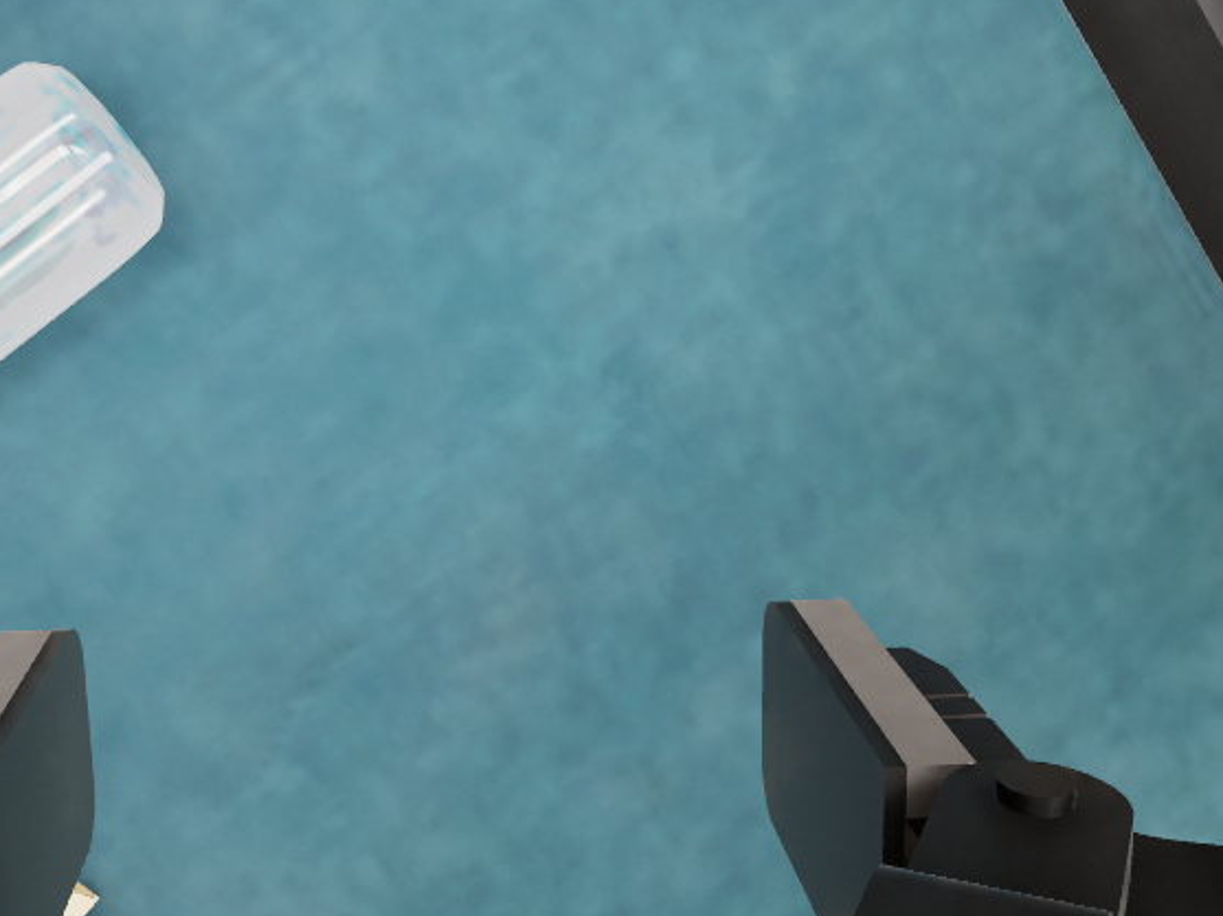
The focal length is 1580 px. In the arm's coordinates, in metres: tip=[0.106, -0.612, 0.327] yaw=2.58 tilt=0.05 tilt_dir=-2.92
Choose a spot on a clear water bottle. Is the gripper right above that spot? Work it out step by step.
Clear water bottle: at (1, 185)
Where the gripper would land: (377, 317)
Error right in the image: about -0.083 m
Error up in the image: about 0.040 m
Image right, in the arm's axes = (cos(yaw), sin(yaw)) = (cos(2.58), sin(2.58)) = (-0.846, 0.533)
Image up, in the arm's axes = (-sin(yaw), cos(yaw)) = (-0.533, -0.846)
Move = error right * image right + error up * image up = -0.083 * (-0.846, 0.533) + 0.040 * (-0.533, -0.846) = (0.049, -0.078) m
Target = tip + move = (0.106, -0.612) + (0.049, -0.078) = (0.155, -0.690) m
Length of the move = sqrt(0.049^2 + (-0.078)^2) = 0.092 m
Lined up (within 0.02 m)? 0.092 >= 0.02, so no
